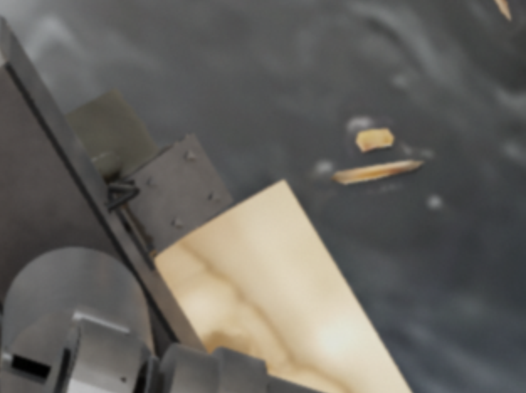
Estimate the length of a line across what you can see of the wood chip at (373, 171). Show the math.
Real span ≈ 3.7 cm
Opposite edges: (330, 179), (421, 164)
Apparent span = √((421 − 330)² + (179 − 164)²) = 92 px
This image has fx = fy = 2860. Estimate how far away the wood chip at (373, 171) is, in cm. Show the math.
Distance = focal length × real span ÷ apparent span = 2860 × 3.7 ÷ 92 = 115.0 cm
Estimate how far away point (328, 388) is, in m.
1.105
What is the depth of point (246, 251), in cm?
112.2
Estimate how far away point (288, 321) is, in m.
1.117
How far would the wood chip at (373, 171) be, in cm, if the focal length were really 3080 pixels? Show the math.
Distance = focal length × real span ÷ apparent span = 3080 × 3.7 ÷ 92 = 123.9 cm
